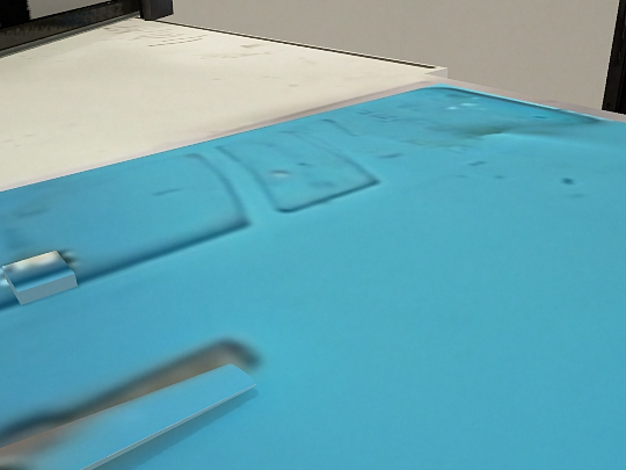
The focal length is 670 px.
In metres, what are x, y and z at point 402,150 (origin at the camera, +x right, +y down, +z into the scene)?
(0.019, -0.018, 0.142)

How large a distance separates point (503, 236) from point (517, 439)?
46 mm

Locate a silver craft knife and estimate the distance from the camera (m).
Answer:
(65, 453), 0.058 m

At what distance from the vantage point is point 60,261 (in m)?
0.095

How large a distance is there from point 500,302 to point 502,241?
0.060 feet

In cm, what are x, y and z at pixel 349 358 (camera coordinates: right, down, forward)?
(0.4, 1.4, 7.5)

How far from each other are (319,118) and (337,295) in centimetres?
8.7

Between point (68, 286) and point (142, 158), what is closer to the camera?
point (68, 286)

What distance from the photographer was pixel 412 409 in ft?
0.217

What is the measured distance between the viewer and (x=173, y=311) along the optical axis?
0.086 metres

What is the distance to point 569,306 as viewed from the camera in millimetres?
83

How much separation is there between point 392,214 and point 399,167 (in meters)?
0.023

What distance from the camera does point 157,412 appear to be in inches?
2.51

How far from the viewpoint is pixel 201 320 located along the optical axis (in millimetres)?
83

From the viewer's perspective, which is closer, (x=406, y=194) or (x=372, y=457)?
(x=372, y=457)

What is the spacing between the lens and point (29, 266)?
9.4 centimetres

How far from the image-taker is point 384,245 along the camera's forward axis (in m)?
0.101
